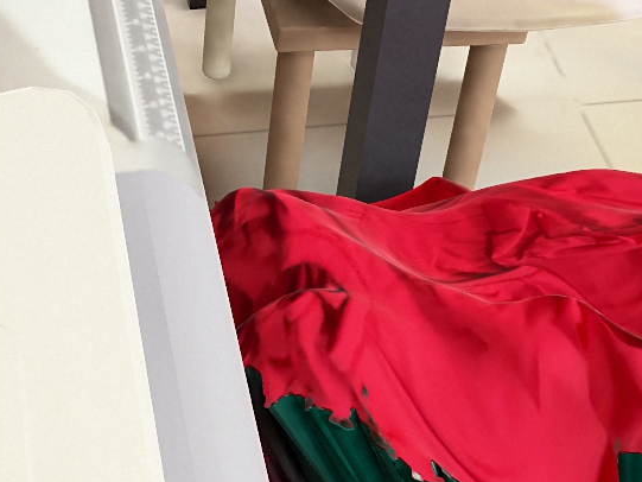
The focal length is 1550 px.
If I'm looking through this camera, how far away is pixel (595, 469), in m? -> 0.883 m
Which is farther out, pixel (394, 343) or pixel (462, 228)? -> pixel (462, 228)
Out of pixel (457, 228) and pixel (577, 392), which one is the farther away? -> pixel (457, 228)
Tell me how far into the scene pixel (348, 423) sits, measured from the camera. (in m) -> 0.850 m
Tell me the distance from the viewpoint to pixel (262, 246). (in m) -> 1.001 m
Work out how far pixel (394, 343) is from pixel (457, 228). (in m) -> 0.211 m
